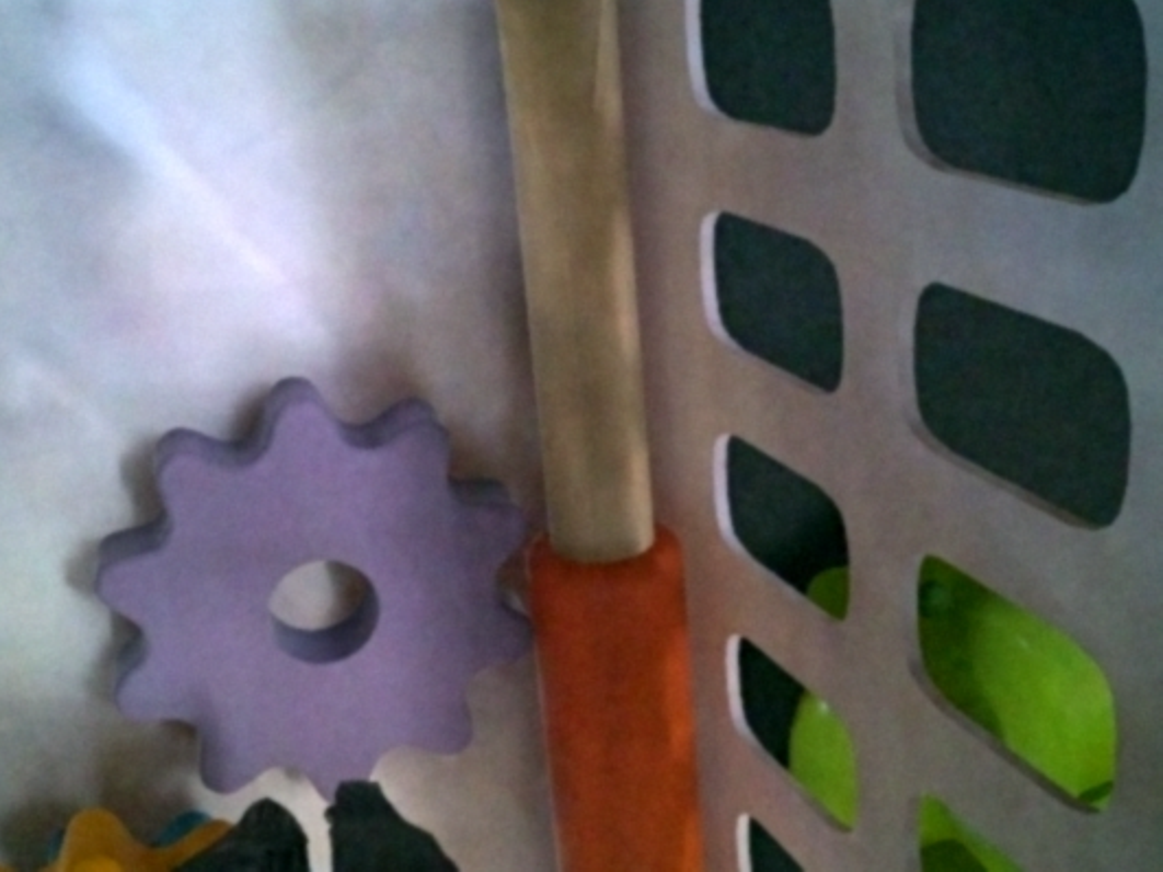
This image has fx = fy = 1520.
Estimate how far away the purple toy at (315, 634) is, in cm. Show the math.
Physical span ≈ 5.3 cm
Opposite edges: (300, 377), (326, 801)
Span in the image = √((326 - 300)² + (801 - 377)²) = 425 px
Depth = focal length · physical span / span in the image = 1520 · 5.3 / 425 = 19.0 cm
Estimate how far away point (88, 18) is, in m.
0.162
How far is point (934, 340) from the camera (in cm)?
20.1
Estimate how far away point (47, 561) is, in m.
0.179
